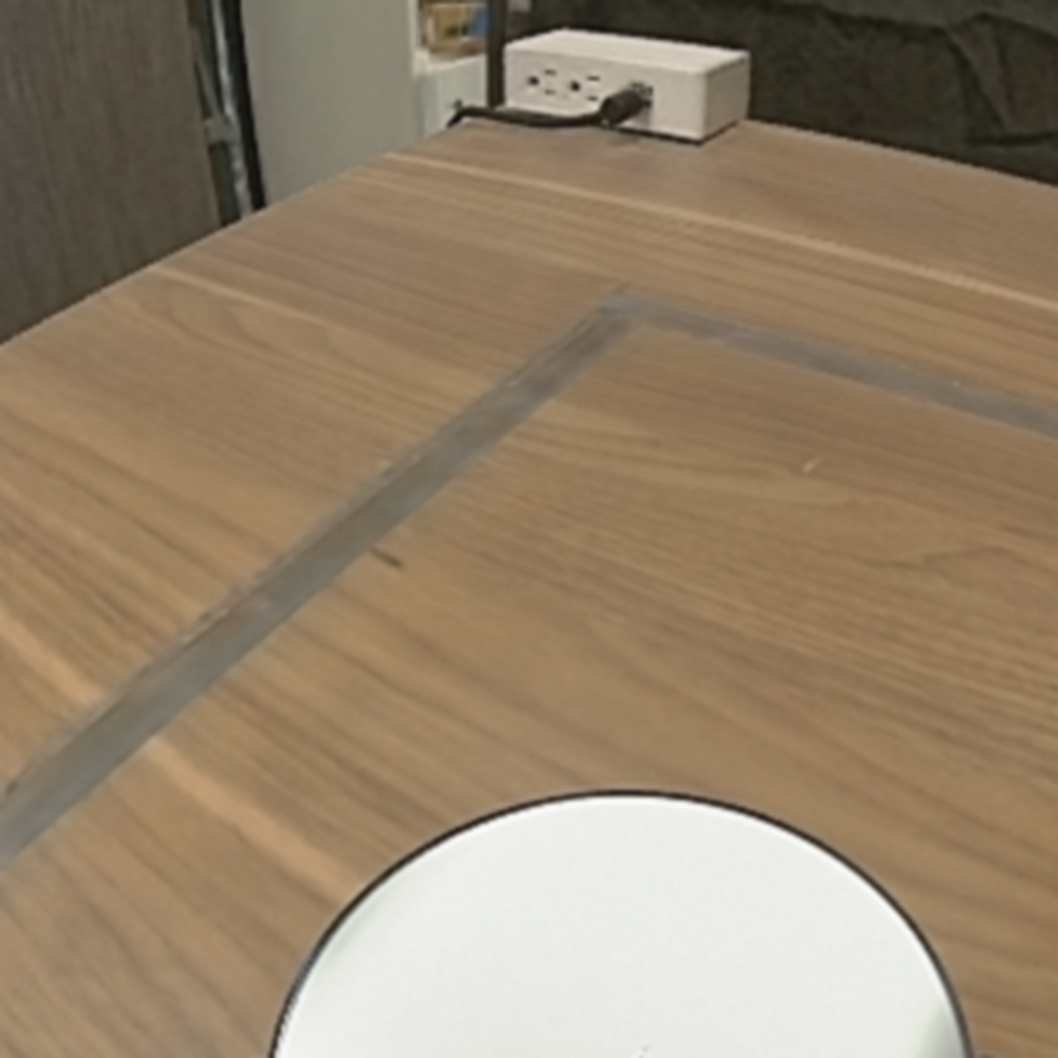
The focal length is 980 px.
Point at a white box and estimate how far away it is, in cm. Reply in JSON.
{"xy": [657, 75], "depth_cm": 53.7}
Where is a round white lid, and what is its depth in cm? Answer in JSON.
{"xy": [523, 1036], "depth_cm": 9.7}
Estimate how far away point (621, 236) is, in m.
0.44
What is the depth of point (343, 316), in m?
0.37
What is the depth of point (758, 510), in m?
0.28
